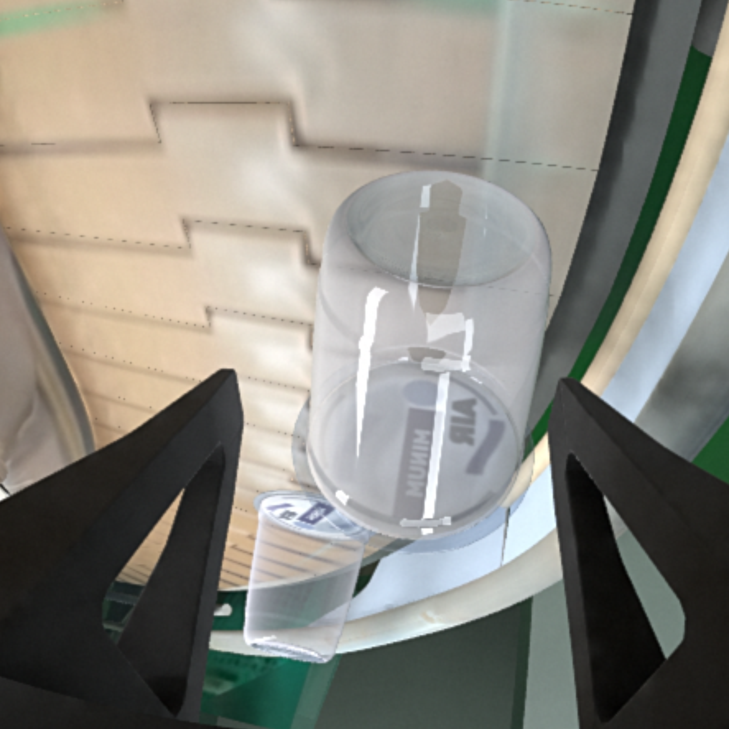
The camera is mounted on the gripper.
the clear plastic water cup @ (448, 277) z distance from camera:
0.107 m
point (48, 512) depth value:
0.062 m
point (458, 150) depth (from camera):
0.126 m
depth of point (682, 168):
0.118 m
